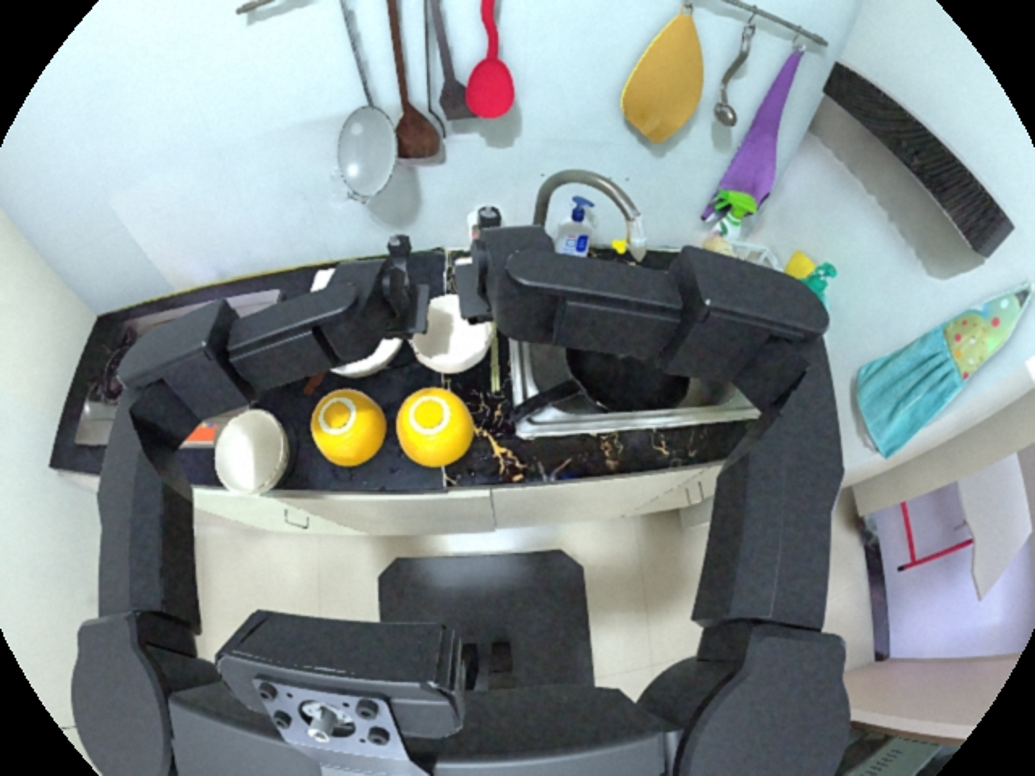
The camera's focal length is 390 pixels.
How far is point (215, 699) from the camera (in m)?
0.124
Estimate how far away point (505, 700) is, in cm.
19.0
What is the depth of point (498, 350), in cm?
75.7
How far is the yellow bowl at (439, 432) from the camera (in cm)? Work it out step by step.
Real span ≈ 13.2 cm
Opposite edges: (406, 399), (462, 455)
Apparent span = sqrt((462 - 406)^2 + (455 - 399)^2) = 79 px
Depth = focal length * real span / apparent span = 390 * 13.2 / 79 = 65.2 cm
